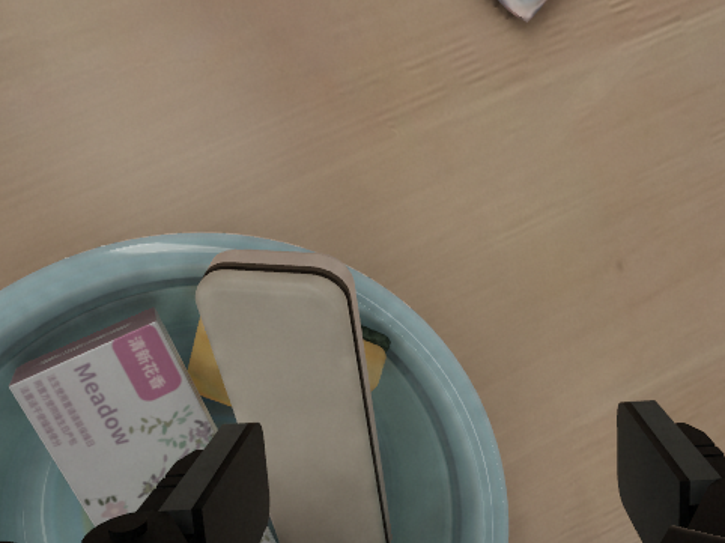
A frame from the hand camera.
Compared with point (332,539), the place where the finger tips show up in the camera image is higher.
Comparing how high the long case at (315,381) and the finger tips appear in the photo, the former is higher.
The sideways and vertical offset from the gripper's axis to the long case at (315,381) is 40 millimeters to the left and 13 millimeters down.
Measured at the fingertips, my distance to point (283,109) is 227 millimeters.
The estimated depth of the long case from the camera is 231 millimeters.
